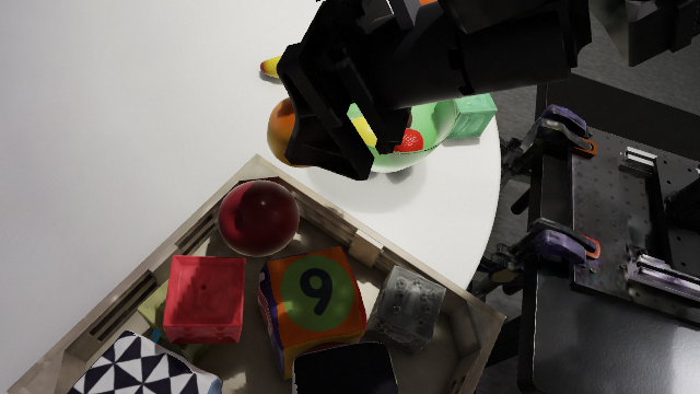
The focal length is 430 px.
Along the camera's viewing axis, the orange cube at (299, 312) is 13.5 in out.
The grey cube at (408, 312) appears at a camera distance of 15.3 in.
The actual distance between point (279, 204) and the orange cube at (299, 312) is close to 4.2 in.
Seen from the camera, the red toy apple at (243, 229) lies further off than point (395, 382) by about 2.5 in.
As the crow flies, the red toy apple at (243, 229) to the grey cube at (408, 312) is 6.7 in.
The red cube at (193, 306) has a depth from the camera of 12.2 in.
From the camera's viewpoint, the farther of point (212, 187) and point (24, 292) is point (212, 187).
The scene depth at point (104, 215) is 17.6 in.
